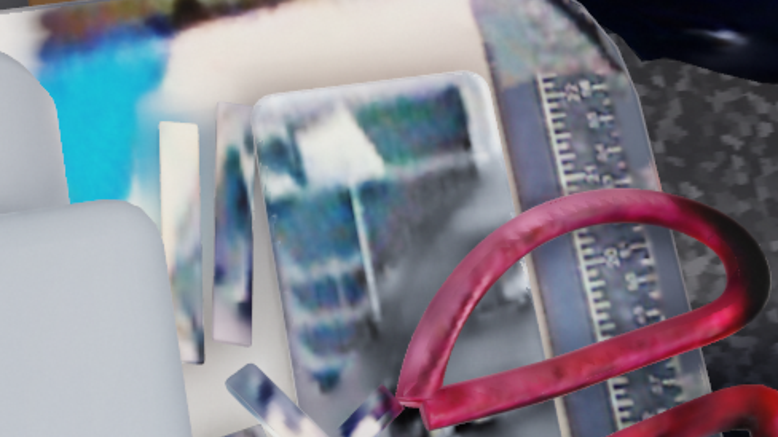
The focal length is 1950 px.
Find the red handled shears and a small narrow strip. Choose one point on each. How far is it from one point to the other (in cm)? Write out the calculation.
Red handled shears: pixel (689, 420), depth: about 53.0 cm
Small narrow strip: pixel (236, 136), depth: about 57.3 cm
Difference in the image plane: about 14.6 cm
Depth difference = 57.3 - 53.0 = 4.3 cm
Total distance = sqrt(difference in the image plane^2 + depth difference^2) = sqrt(14.6^2 + 4.3^2) = 15.2 cm
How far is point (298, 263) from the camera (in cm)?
55.6
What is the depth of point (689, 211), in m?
0.549
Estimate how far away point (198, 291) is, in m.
0.557
